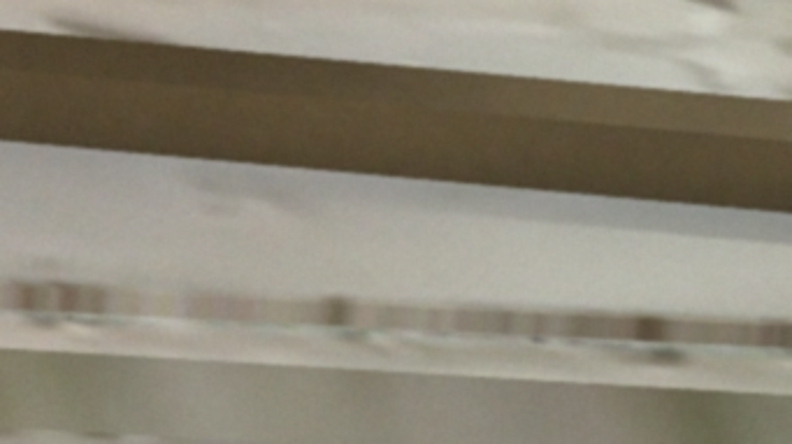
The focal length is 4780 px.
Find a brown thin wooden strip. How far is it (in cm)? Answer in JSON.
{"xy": [56, 73], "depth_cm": 56.8}
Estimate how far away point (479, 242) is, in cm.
55.7
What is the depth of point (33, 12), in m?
0.607
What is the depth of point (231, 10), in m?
0.612
